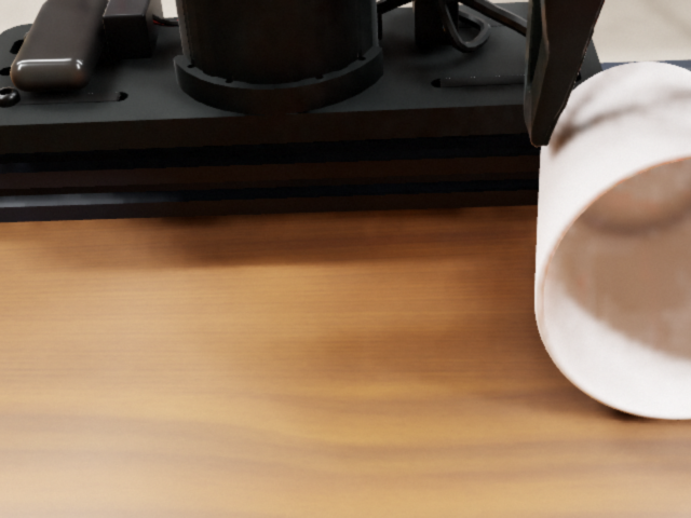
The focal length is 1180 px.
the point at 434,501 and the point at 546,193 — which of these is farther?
the point at 546,193

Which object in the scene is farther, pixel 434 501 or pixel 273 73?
pixel 273 73

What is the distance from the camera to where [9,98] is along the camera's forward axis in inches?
14.36

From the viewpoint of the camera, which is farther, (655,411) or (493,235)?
(493,235)

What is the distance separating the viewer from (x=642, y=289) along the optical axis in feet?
1.11

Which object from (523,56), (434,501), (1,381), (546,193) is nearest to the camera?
(434,501)

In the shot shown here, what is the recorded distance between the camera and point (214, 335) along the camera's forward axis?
33.6cm

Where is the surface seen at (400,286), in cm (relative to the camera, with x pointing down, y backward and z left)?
(0.8, -35.0, -1.6)

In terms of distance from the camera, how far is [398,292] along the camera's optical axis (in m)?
0.35

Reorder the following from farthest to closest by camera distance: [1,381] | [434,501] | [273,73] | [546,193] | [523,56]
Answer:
[523,56], [273,73], [1,381], [546,193], [434,501]

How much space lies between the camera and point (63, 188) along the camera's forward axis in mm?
383

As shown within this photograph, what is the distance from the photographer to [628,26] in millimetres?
2158

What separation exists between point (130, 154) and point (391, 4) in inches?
3.86

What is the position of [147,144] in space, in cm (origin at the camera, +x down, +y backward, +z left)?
(-3.5, -36.0, 6.0)

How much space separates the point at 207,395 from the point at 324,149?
0.10 metres

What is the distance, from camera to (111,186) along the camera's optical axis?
0.38 m

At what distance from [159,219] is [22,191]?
4.6 centimetres

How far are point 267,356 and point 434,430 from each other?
0.177 feet

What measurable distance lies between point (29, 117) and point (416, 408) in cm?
15.1

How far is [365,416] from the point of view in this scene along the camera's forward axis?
30.7 cm

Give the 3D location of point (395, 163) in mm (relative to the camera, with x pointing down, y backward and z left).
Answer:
(-30, -371, -16)

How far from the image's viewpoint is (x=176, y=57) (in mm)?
367

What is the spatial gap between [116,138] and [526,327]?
136mm
